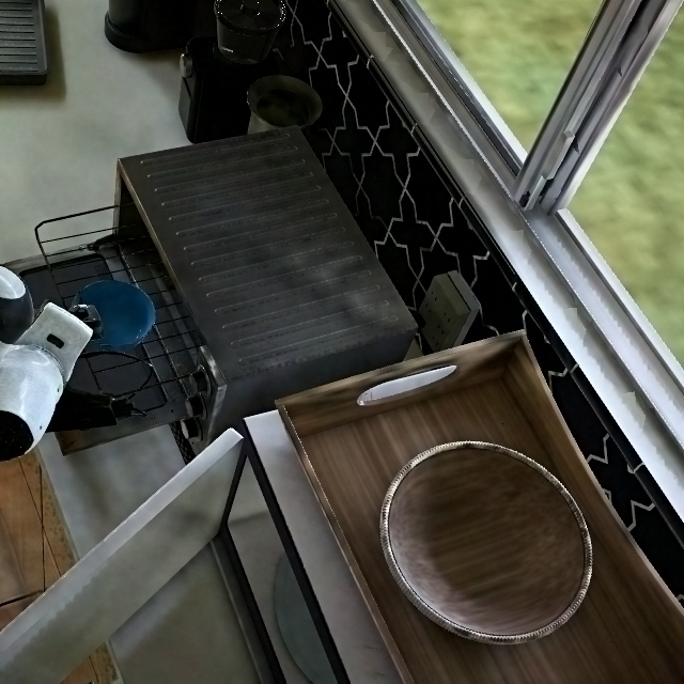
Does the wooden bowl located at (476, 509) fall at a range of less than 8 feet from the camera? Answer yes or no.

yes

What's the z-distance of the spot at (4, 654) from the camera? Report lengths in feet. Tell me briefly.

Maybe 3.7 feet.

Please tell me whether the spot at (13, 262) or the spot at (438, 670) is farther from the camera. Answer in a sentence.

The spot at (13, 262) is the farther one.

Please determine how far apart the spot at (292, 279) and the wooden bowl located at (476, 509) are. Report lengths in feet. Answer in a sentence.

That's roughly 1.4 feet.

